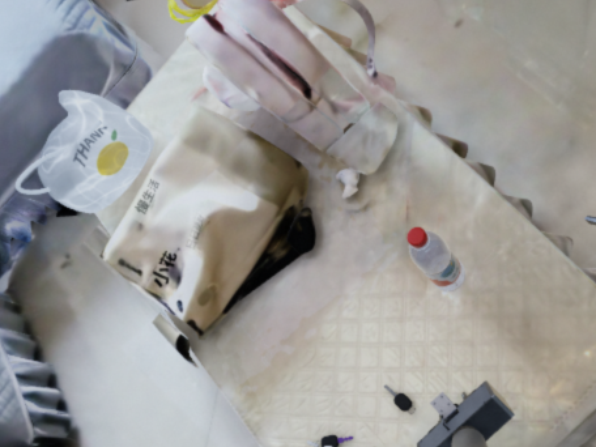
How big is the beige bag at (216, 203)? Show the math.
Physical size ~ 41.9 cm
Endpoints: (151, 301), (261, 137)
Size in the image = sqrt((261 - 151)**2 + (301 - 137)**2) = 197 px
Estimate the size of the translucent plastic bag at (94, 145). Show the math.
Physical size ~ 26.1 cm
Endpoints: (65, 205), (114, 104)
Size in the image = sqrt((114 - 65)**2 + (205 - 104)**2) = 112 px
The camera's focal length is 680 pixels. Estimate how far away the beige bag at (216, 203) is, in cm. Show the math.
Depth = focal length * physical size / size in the image = 680 * 41.9 / 197 = 144.6 cm
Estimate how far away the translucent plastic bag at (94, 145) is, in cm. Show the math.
Depth = focal length * physical size / size in the image = 680 * 26.1 / 112 = 158.5 cm
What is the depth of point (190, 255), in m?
1.400
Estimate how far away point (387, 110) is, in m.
1.373
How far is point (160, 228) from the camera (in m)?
1.467
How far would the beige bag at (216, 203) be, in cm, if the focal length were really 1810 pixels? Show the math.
Depth = focal length * physical size / size in the image = 1810 * 41.9 / 197 = 385.0 cm
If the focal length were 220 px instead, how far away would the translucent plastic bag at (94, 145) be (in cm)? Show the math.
Depth = focal length * physical size / size in the image = 220 * 26.1 / 112 = 51.3 cm
